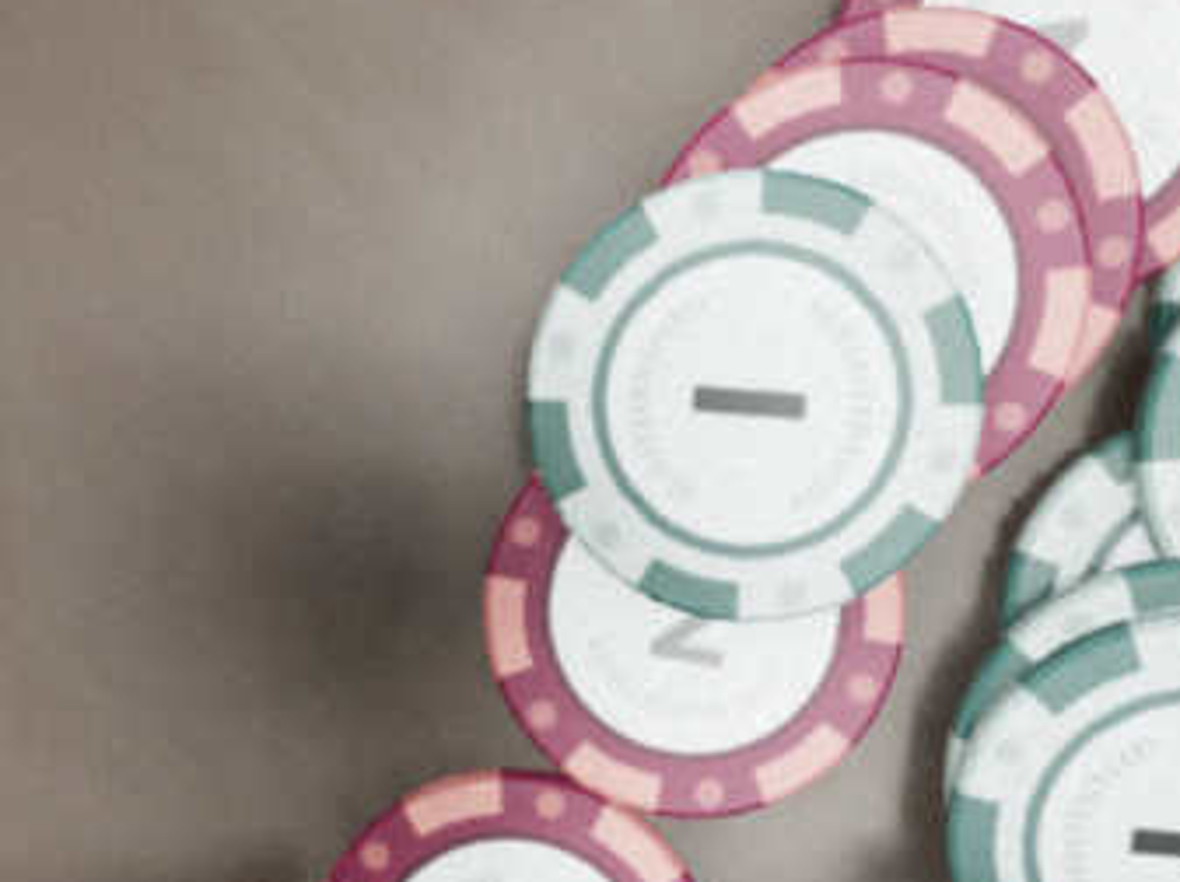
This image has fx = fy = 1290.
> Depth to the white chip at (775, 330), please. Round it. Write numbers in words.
four inches
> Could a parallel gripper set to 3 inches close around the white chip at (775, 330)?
yep
